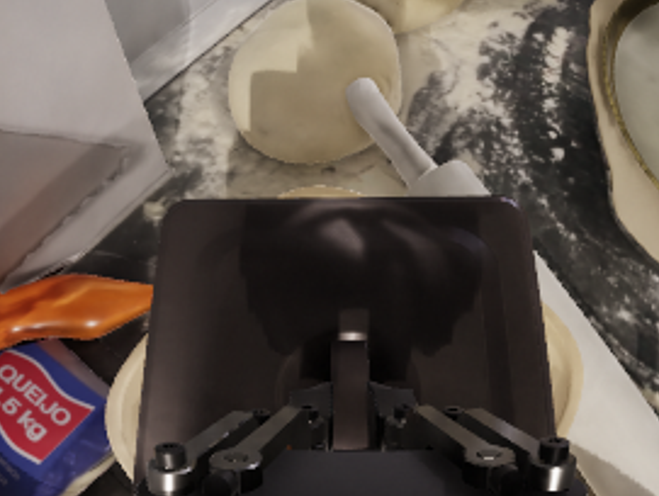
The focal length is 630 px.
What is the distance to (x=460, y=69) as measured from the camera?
1.974 ft

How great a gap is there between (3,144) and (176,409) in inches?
9.56

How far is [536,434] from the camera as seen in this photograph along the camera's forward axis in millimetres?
223

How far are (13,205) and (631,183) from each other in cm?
52.3

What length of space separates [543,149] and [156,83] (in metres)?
0.383

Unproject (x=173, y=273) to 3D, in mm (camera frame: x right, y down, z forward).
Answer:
(-64, 11, 253)

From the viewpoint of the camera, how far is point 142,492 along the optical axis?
0.380 feet

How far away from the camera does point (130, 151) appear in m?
0.484

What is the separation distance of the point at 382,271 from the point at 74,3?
0.256 m

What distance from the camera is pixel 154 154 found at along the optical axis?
1.683 feet

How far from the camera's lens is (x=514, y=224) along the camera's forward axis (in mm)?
261

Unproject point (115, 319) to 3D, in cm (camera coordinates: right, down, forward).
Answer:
(-16.2, 5.7, 46.0)

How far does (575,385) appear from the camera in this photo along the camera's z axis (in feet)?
0.815

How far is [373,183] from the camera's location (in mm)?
545

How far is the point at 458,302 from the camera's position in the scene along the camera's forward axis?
0.242 meters

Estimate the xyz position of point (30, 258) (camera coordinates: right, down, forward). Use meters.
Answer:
(-0.236, 0.013, 0.459)
